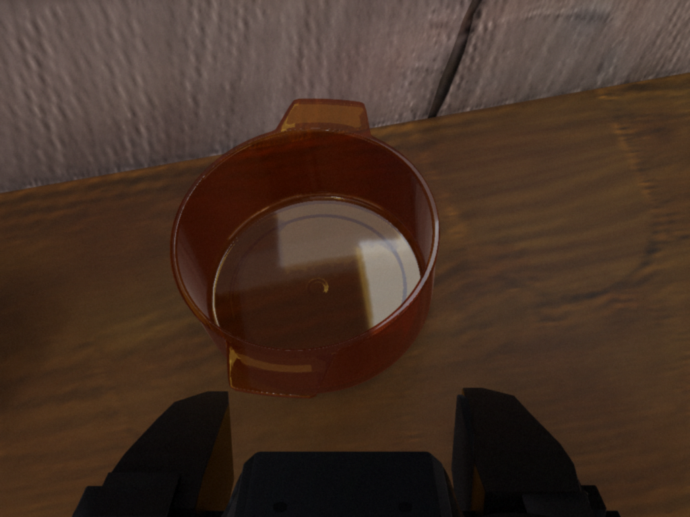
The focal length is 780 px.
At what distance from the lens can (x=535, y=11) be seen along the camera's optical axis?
0.902 feet

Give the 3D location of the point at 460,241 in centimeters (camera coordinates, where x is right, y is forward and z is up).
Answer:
(4.2, 28.4, 0.6)

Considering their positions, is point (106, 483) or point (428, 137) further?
point (428, 137)

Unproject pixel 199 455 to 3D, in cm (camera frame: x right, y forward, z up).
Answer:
(-2.8, 15.0, -3.8)

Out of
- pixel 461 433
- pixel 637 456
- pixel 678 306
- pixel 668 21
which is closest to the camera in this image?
pixel 461 433

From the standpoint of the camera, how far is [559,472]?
0.142 meters

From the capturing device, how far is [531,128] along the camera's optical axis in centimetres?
30.7

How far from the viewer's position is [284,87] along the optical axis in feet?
0.945

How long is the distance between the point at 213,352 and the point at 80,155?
97mm

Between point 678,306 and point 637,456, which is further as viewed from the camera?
point 678,306

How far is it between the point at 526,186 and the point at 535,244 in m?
0.025

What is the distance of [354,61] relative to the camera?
0.282m

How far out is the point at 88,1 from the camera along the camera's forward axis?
0.798 ft

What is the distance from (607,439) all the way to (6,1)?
22.8 centimetres

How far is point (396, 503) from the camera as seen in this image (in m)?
0.101

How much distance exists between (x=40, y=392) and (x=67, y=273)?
46mm

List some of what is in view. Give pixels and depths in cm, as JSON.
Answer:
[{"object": "reddish-brown pot", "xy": [340, 269], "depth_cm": 27.9}]

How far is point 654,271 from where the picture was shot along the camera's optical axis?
0.271 m
